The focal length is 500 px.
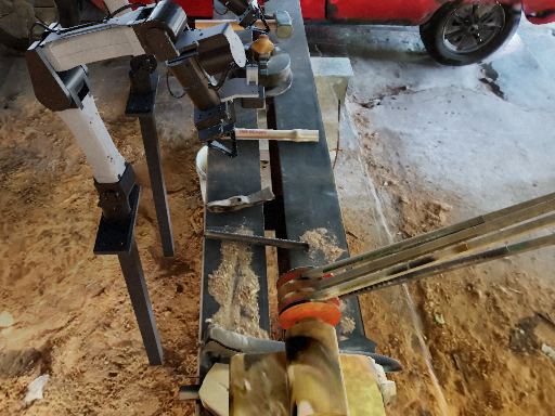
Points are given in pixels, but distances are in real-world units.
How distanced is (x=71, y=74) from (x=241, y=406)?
0.65 m

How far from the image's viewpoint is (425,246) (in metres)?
0.64

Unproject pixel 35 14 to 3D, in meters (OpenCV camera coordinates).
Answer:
(-1.383, -1.104, 2.837)

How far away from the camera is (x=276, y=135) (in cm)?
140.6

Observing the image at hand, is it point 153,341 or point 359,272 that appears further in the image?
point 153,341

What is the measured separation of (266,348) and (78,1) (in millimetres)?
2651

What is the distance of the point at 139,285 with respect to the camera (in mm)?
1385

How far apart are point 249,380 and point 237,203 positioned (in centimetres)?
60.4

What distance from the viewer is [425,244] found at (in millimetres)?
638

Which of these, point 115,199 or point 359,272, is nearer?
point 359,272

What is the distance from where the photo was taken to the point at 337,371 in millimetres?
636

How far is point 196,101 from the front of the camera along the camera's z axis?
34.57 inches

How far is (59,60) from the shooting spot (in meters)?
0.84

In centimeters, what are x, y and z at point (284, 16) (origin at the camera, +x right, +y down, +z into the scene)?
(2.1, -56.9, 147.8)

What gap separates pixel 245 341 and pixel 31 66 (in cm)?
62.9

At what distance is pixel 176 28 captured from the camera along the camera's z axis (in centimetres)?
78.1

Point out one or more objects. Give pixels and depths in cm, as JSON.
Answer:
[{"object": "pale wooden handle", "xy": [294, 134], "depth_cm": 140.8}, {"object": "drive belts", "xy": [324, 270], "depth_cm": 68.8}]

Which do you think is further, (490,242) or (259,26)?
(259,26)
